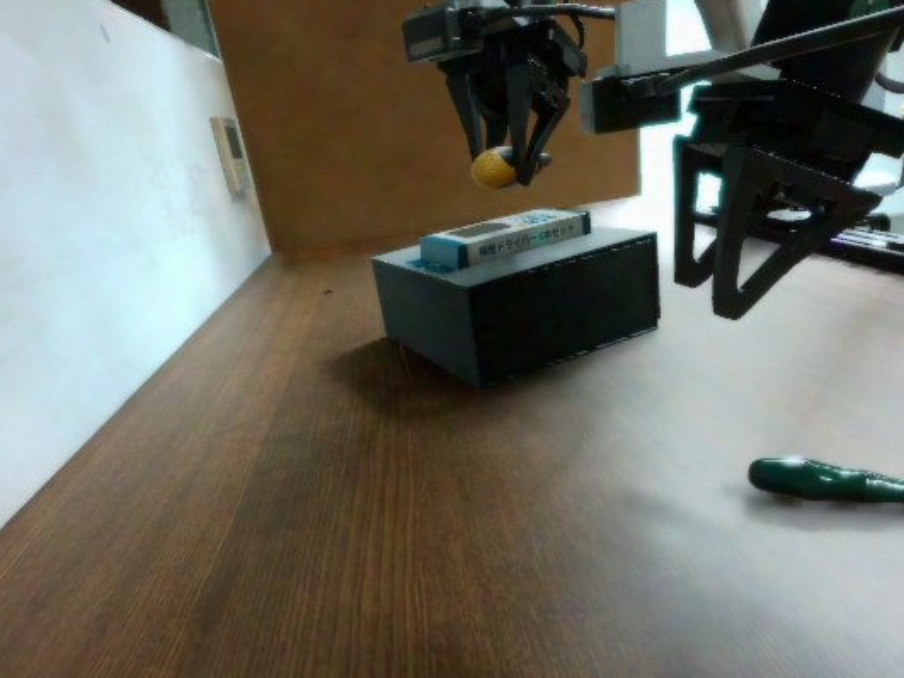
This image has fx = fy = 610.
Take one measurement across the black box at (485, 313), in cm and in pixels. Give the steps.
Real span: about 26.2 cm
Edges: (384, 325), (660, 293)
Span in the image = sqrt((660 - 384)^2 + (325 - 293)^2) = 278 px
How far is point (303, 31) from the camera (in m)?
1.15
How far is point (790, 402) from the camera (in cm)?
38.4
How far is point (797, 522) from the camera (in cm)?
27.8
